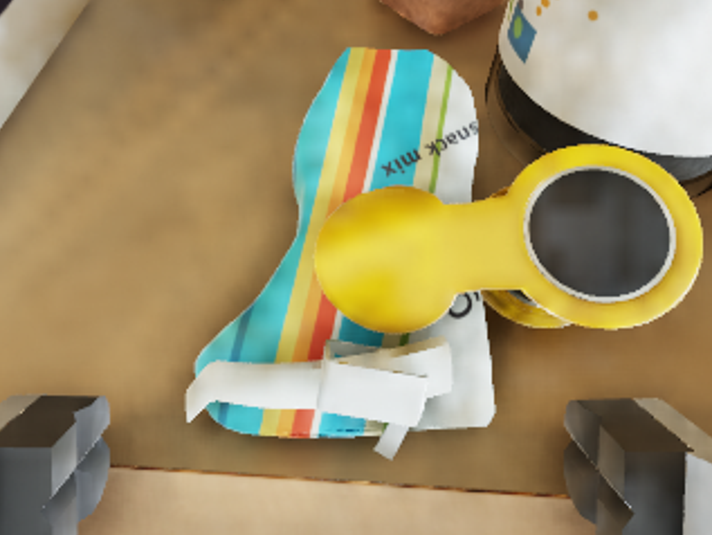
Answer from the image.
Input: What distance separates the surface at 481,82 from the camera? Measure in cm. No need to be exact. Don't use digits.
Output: seventeen centimetres
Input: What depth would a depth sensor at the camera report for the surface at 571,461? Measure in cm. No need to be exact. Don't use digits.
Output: nine centimetres
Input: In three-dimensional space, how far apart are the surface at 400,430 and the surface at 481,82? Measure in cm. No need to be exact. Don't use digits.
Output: twelve centimetres
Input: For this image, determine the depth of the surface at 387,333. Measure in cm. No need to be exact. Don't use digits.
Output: eleven centimetres
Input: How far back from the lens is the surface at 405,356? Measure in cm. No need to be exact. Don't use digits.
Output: ten centimetres
